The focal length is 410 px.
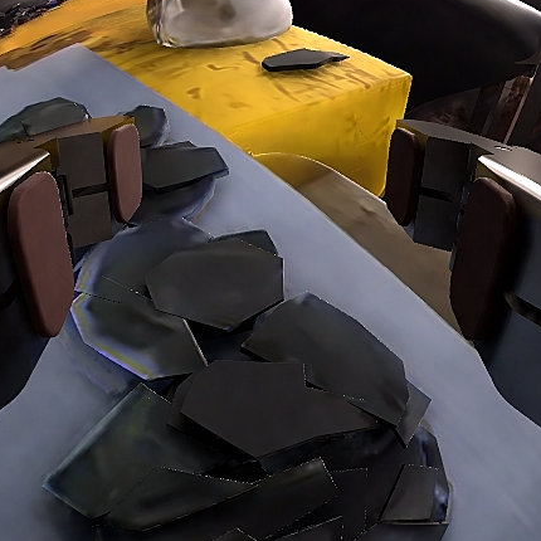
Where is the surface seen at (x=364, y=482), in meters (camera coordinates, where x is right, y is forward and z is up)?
(0.031, 0.122, -0.071)

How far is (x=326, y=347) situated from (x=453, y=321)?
0.271 ft

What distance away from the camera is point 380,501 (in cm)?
13.0

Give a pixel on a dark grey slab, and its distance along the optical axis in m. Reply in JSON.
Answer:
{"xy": [190, 288], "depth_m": 0.168}

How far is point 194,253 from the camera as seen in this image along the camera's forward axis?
0.590ft

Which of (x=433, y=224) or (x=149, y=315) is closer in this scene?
(x=433, y=224)

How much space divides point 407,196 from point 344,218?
11.7 cm

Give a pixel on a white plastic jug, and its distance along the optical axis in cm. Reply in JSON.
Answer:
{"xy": [180, 14], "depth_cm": 32.9}

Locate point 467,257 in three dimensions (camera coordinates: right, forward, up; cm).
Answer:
(4.0, 7.6, 0.3)

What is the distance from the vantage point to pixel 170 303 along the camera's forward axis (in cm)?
16.2

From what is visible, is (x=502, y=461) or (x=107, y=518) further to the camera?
(x=502, y=461)

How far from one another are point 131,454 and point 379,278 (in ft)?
0.46

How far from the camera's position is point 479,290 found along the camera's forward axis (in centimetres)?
6.8

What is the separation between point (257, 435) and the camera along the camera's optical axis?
0.12 meters

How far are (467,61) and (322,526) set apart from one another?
3.016 feet

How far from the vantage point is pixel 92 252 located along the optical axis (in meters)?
0.18

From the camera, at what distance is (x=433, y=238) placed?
116mm

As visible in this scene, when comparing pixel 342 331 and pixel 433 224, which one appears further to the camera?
pixel 342 331

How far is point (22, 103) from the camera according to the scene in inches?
11.96
